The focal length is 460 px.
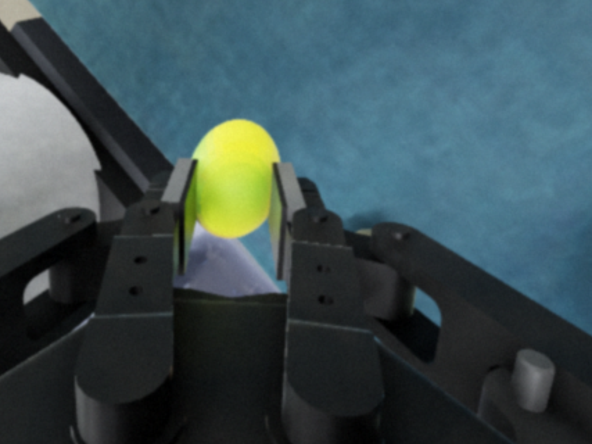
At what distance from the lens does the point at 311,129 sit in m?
0.234

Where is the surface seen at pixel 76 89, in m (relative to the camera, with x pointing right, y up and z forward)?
(-0.142, 0.085, 0.265)

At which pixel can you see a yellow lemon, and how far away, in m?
(244,179), 0.148 m

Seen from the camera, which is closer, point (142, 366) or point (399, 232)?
point (142, 366)

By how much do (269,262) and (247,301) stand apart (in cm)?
19.7

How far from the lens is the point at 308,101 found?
22.6cm

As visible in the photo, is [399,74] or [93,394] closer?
[93,394]

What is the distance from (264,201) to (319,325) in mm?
85

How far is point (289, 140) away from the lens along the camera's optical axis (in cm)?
24.0

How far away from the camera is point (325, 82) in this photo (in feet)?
0.715

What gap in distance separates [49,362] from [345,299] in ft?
0.155

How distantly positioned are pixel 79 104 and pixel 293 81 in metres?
0.144

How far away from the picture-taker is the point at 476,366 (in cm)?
9.9

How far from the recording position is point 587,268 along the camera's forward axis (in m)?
0.237

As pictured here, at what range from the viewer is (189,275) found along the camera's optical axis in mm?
453

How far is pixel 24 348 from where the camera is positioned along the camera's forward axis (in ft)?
0.316

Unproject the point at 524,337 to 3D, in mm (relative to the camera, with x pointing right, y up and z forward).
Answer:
(35, -16, 90)
